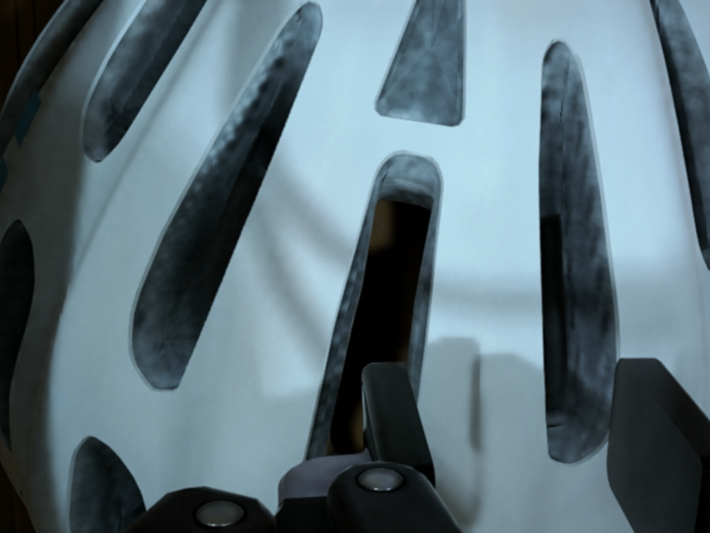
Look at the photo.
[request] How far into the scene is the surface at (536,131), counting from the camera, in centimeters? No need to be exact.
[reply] 20 centimeters
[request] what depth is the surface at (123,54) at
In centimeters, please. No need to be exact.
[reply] 23 centimeters
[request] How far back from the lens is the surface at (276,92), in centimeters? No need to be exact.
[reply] 21 centimeters
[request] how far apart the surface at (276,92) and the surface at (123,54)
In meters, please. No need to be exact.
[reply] 0.04 meters
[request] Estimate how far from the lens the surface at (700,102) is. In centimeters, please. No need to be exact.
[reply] 22 centimeters
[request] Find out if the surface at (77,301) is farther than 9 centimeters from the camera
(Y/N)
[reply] Y
